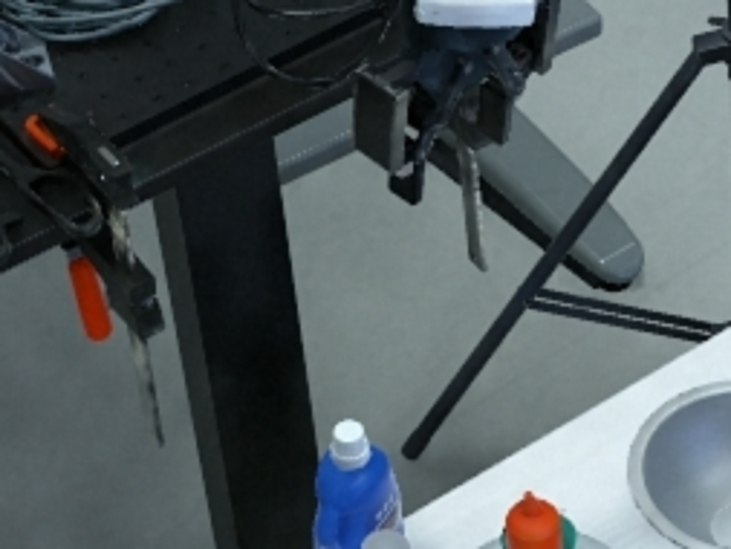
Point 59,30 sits 1.94 metres from the camera.
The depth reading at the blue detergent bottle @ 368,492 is 1.88 metres.
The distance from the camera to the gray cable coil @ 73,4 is 1.95 metres.
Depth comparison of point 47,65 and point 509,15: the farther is point 47,65.
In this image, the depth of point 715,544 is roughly 1.94 metres.
